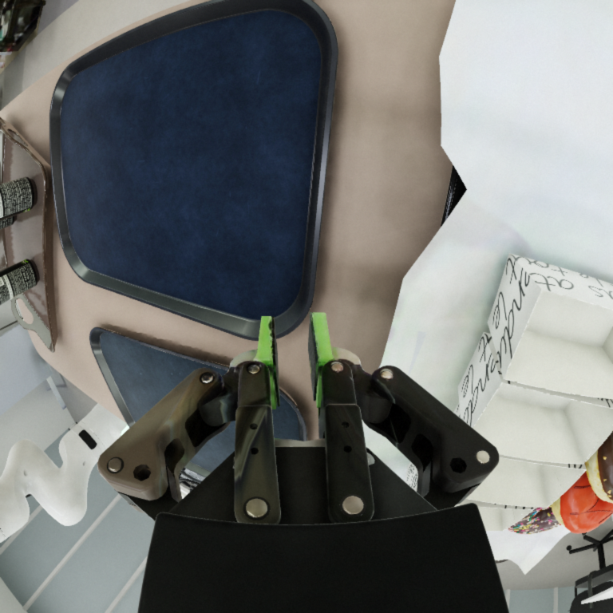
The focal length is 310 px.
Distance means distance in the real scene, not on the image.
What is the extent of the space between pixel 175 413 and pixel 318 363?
0.196 ft

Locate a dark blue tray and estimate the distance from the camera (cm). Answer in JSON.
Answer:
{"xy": [212, 190], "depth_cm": 21.3}

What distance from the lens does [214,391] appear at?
0.347 feet

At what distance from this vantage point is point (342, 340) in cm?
23.6

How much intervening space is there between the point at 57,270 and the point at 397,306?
1.581ft

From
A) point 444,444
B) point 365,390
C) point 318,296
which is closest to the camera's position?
point 444,444

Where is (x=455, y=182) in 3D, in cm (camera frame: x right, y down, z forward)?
(7.6, -6.3, 13.5)

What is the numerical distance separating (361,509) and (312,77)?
8.38 inches

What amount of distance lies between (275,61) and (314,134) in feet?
0.20

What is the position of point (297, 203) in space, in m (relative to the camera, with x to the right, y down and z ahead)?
(-0.006, -0.068, 0.196)

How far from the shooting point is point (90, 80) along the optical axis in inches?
7.86

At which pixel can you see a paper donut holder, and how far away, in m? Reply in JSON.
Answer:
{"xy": [554, 325], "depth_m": 0.160}

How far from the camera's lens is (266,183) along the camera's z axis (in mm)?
197

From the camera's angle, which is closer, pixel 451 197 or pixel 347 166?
pixel 451 197

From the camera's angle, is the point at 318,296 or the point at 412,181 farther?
the point at 318,296

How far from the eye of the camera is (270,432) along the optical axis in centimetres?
8.7

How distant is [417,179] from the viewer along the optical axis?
166mm

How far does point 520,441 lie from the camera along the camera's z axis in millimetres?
157

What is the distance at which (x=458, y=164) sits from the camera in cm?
11.6

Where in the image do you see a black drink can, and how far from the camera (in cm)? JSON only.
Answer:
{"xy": [9, 288], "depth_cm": 33.6}
